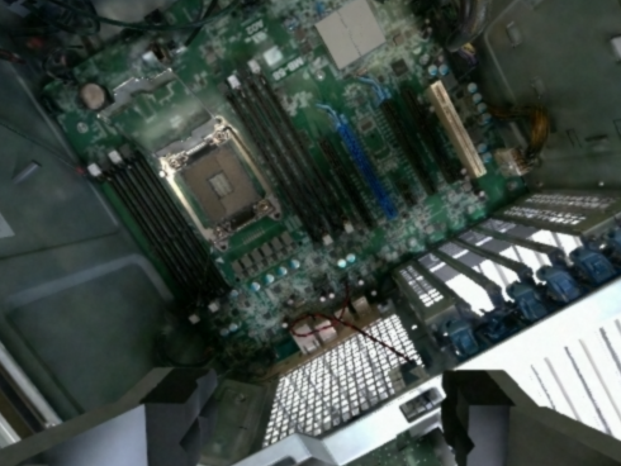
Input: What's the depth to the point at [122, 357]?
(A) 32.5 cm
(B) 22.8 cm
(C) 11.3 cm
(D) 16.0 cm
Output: (B)
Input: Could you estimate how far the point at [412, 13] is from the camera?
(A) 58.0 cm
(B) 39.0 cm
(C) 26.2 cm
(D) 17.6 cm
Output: (C)
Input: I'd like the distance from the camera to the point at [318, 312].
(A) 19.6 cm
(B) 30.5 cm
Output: (B)
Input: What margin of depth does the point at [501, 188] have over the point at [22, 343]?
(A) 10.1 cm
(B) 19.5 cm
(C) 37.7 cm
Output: (A)
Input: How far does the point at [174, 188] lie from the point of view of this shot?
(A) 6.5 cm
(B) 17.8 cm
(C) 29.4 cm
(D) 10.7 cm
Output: (C)
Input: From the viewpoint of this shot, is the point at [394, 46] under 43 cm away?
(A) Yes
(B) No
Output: (A)
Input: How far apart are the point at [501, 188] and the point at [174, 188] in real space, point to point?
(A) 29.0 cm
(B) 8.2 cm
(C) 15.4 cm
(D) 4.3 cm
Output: (A)
